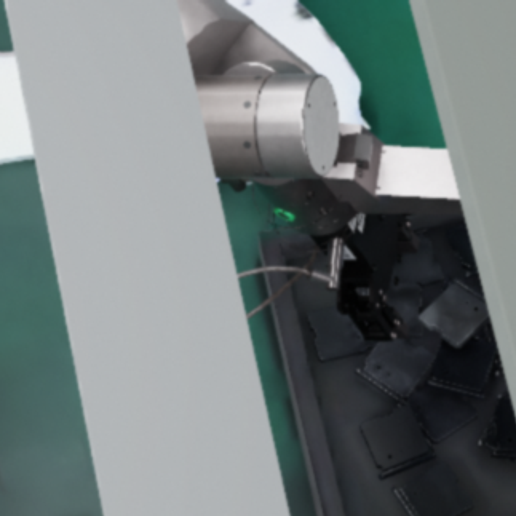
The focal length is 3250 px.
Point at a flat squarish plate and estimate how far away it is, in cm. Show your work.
Pixel: (384, 443)
Endpoints: (386, 415), (408, 469)
Apparent size = √((408 - 386)² + (469 - 415)²) = 58 px
Physical size ≈ 4.0 cm
Distance = focal length · physical size / apparent size = 3250 · 4.0 / 58 = 224.1 cm
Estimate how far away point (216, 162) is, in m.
1.88
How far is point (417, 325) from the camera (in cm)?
218.4
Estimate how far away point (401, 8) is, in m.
2.31
